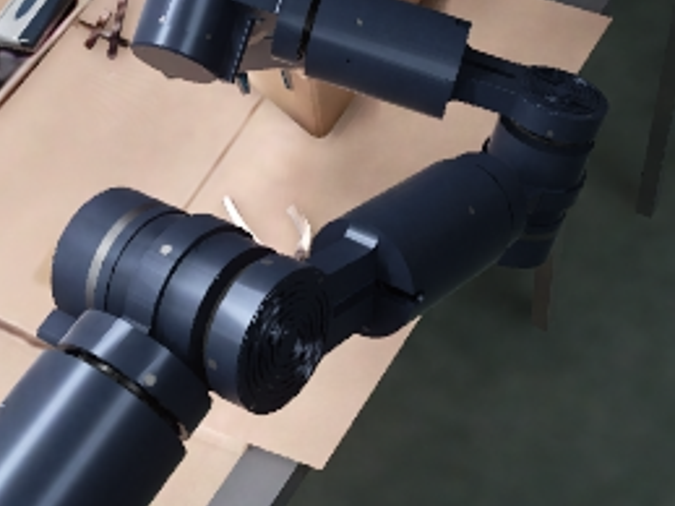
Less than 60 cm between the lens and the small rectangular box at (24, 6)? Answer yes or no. no
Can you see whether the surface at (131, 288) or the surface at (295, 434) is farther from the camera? the surface at (295, 434)
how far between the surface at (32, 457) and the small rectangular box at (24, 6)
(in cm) about 90.3 cm
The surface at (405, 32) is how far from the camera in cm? about 93.8 cm
